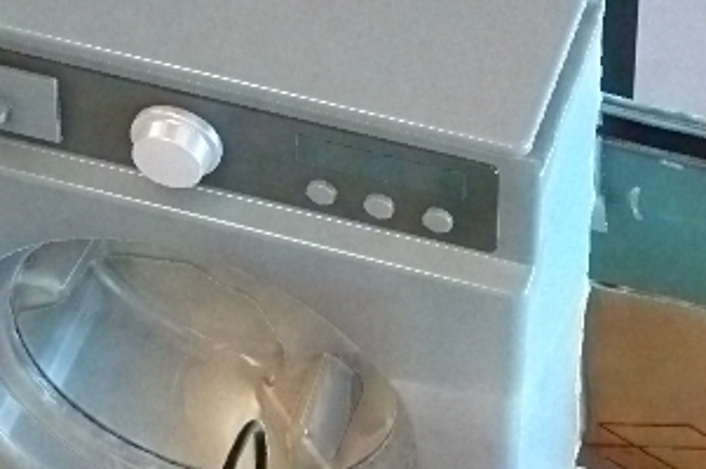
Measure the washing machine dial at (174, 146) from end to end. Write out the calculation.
Real span ≈ 4.7 cm
Edges: (133, 146), (222, 146)
Span in the image = 222 - 133 = 89 px
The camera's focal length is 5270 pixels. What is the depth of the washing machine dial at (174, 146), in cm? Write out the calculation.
Distance from the camera = focal length · real span / span in the image = 5270 · 4.7 / 89 = 278.3 cm
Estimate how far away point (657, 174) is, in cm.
312.6
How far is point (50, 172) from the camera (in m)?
2.832
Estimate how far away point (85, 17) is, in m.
2.773
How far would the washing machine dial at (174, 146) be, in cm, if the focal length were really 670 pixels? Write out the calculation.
Distance from the camera = focal length · real span / span in the image = 670 · 4.7 / 89 = 35.4 cm
